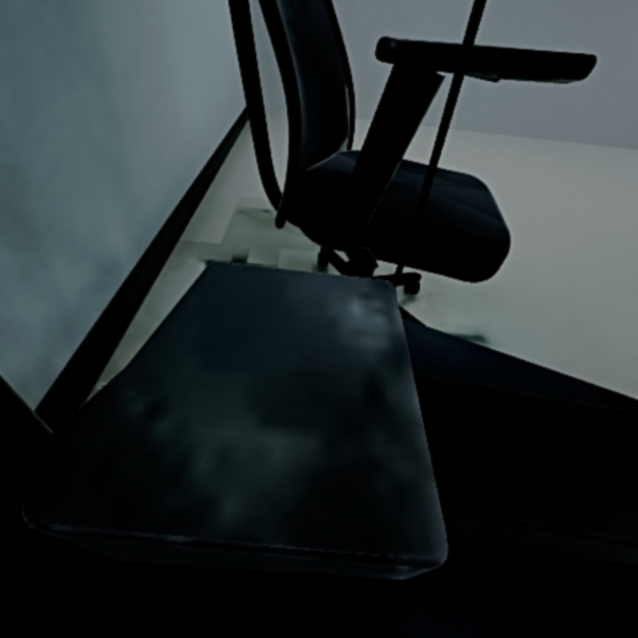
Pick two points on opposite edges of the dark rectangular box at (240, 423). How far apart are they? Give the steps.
Actual size: about 8.2 cm
Edge pixels: (232, 570), (250, 264)
Size in the image = sqrt((250 - 232)^2 + (570 - 264)^2) = 307 px
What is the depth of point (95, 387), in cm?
79.1
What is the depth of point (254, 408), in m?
0.071
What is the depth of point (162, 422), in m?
0.067
